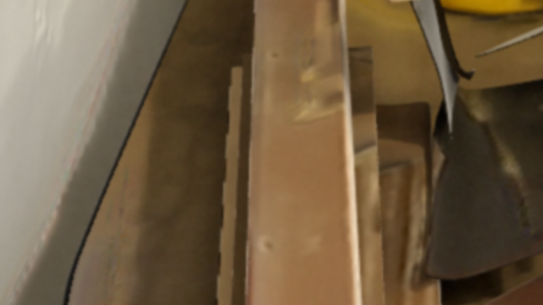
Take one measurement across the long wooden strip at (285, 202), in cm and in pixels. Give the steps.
Real size ≈ 3.7 cm
Edges: (247, 202), (355, 202)
Apparent size = 355 − 247 = 108 px
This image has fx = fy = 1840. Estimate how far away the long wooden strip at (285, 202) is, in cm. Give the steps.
Distance = focal length × real size / apparent size = 1840 × 3.7 / 108 = 63.0 cm
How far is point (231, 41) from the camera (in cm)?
86.1
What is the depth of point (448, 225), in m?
0.694
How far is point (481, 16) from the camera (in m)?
0.876
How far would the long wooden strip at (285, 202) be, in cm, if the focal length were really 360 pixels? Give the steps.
Distance = focal length × real size / apparent size = 360 × 3.7 / 108 = 12.3 cm
